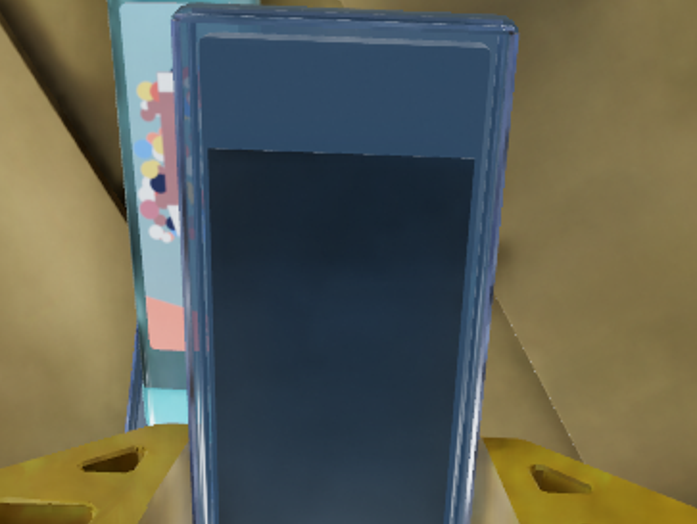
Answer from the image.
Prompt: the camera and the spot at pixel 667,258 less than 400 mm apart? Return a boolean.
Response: true

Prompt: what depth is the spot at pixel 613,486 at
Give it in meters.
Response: 0.082 m

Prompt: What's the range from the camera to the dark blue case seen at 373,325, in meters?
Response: 0.082 m

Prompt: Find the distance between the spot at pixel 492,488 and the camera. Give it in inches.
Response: 3.4 in

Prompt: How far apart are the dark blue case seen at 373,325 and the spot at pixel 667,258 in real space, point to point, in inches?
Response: 5.1 in

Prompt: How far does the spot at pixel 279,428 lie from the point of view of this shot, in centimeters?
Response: 8.7 cm

